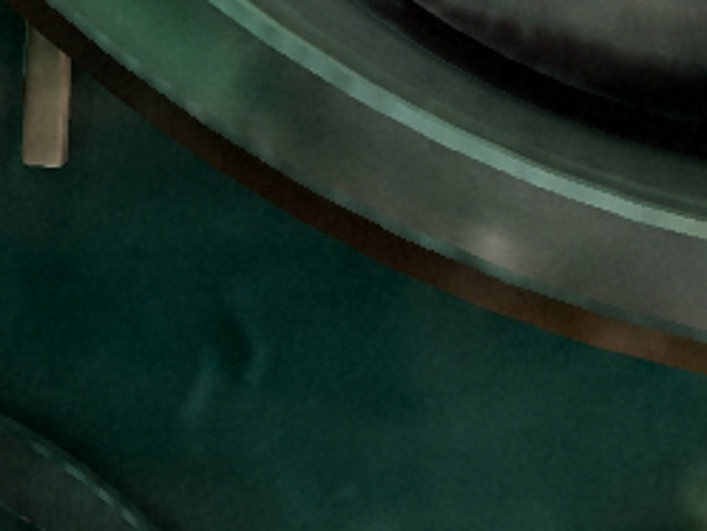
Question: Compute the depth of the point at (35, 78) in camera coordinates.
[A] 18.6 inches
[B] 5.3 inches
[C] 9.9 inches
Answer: B

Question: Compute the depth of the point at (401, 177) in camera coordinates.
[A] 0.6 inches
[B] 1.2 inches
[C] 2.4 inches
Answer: C

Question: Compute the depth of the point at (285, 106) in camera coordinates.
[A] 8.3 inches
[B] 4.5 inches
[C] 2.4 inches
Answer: C

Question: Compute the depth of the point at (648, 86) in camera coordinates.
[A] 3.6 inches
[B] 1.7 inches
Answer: A

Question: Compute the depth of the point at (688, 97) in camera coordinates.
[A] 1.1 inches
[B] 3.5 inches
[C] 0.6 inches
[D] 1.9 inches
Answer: B

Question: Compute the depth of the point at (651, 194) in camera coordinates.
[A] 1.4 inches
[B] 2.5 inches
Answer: B

